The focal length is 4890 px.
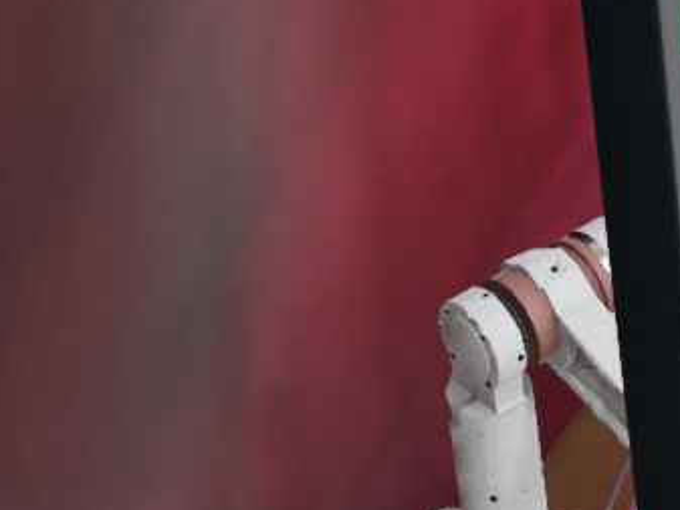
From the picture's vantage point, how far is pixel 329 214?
3114 millimetres

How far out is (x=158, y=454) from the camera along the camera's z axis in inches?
109.92

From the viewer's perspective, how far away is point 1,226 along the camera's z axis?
8.226 feet

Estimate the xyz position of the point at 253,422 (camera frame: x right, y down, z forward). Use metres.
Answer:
(-0.053, 0.102, 2.982)

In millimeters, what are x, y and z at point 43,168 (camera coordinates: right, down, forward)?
(-155, -45, 2558)

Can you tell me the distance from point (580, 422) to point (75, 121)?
0.98 metres

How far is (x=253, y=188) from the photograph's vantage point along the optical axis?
2958 mm

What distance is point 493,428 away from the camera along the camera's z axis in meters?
2.24

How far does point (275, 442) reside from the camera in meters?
3.03

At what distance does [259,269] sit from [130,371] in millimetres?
267

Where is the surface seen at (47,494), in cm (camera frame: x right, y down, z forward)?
(-15.5, 12.8, 260.1)

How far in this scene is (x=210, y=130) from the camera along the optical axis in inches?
112.36

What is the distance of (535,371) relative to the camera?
11.271 ft

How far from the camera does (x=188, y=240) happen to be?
2825 mm

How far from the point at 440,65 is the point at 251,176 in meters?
0.34

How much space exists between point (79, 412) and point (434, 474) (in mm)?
691
